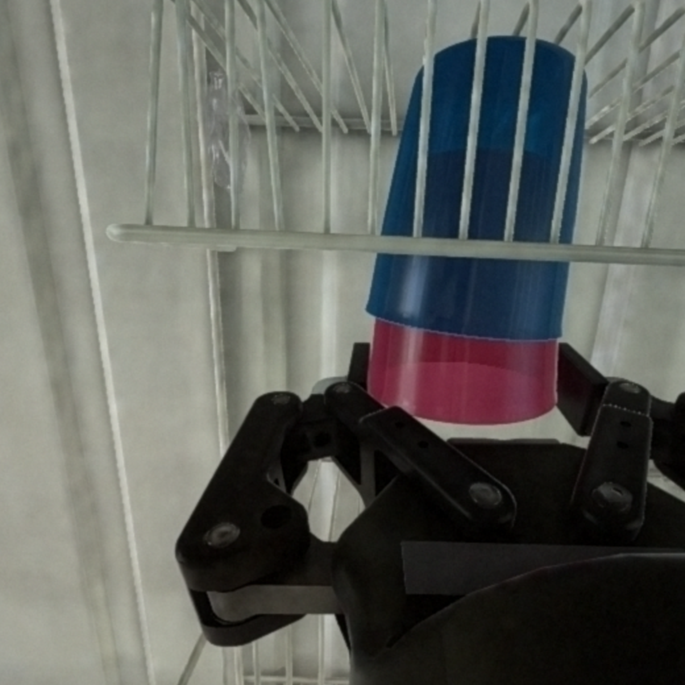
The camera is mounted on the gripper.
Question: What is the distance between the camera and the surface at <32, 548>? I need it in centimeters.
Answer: 30.4 cm.

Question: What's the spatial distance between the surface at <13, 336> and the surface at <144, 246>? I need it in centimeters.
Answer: 11.1 cm.

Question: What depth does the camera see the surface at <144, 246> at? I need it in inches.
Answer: 9.7 in.

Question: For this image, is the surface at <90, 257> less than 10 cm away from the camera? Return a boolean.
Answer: False

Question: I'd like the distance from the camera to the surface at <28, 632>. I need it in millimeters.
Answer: 321 mm.

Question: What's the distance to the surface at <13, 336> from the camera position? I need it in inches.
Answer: 10.7 in.

